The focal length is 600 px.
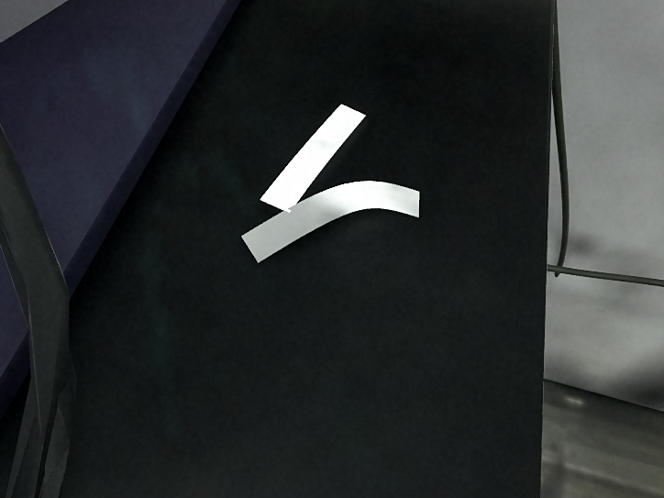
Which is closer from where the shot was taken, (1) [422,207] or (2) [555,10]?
(1) [422,207]

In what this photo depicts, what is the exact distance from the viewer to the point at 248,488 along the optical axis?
14.6 cm

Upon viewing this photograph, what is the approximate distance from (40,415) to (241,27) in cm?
18.5

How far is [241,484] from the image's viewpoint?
0.481 feet

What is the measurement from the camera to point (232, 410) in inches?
6.17

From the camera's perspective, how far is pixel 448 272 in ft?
0.614

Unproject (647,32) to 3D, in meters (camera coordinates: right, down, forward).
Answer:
(0.251, -0.173, 0.477)

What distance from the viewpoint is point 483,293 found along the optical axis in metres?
0.184

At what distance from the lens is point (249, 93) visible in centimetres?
22.6

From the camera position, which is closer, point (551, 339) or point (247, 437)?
point (247, 437)

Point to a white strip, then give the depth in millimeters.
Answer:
[329, 137], 212 millimeters

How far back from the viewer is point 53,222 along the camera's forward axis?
17.0cm

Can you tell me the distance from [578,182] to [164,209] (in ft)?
1.742

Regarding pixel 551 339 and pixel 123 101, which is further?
pixel 551 339

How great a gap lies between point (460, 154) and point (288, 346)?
0.098 metres

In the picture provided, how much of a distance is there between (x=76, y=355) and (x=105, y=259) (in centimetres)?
3.1

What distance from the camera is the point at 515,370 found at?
0.170 meters

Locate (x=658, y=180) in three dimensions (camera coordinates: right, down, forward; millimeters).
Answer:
(322, -68, 592)
